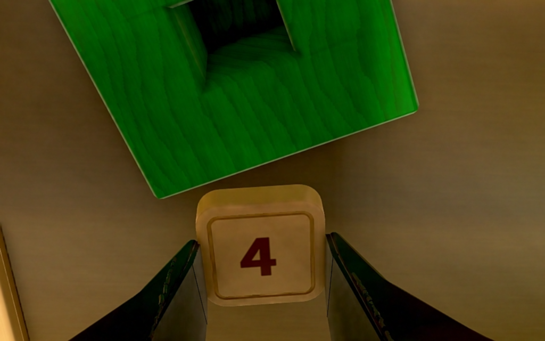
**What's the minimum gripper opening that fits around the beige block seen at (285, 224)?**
I'd say 2.7cm.

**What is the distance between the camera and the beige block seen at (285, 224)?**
Maybe 14.1cm.

